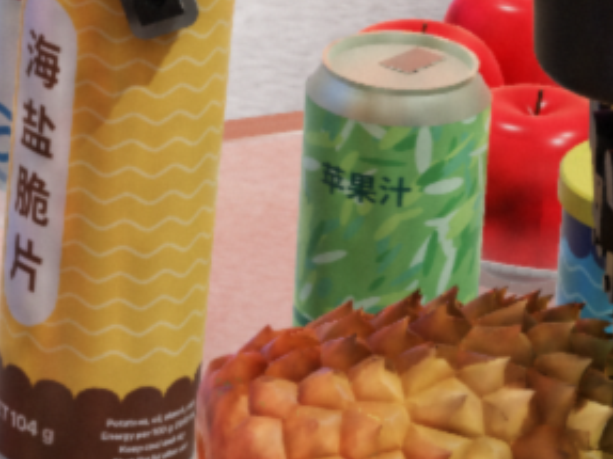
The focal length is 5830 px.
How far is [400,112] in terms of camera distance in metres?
2.035

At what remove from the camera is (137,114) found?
71.91 inches

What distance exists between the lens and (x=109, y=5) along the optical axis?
1813 millimetres

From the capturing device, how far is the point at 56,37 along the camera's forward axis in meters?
1.824

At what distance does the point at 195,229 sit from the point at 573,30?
33.3 cm

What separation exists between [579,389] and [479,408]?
0.098 feet

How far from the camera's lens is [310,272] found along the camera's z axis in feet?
6.800

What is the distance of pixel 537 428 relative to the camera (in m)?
1.580

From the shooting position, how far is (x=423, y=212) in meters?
2.049

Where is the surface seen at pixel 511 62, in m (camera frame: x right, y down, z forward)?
(0.079, -0.064, 2.236)

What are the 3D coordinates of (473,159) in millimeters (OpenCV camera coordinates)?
(59, -25, 2054)

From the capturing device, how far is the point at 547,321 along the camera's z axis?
160.5 cm

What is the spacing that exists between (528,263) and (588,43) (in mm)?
603

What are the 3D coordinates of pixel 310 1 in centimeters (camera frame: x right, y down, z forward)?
(0.3, -13.7, 350.2)

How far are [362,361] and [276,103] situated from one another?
1.766 m

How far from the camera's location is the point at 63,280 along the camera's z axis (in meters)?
1.850
